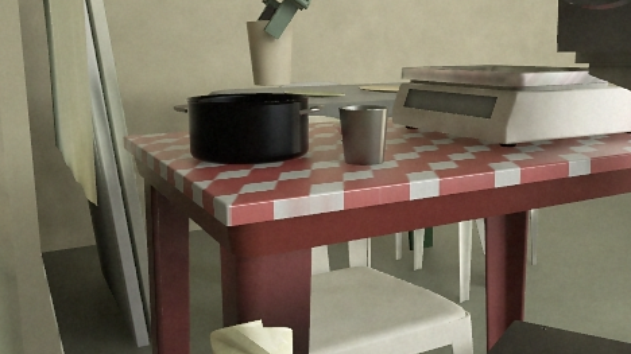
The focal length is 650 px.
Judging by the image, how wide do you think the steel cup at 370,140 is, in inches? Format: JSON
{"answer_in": 2.4}

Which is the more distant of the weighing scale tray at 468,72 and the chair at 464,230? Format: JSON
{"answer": "chair"}

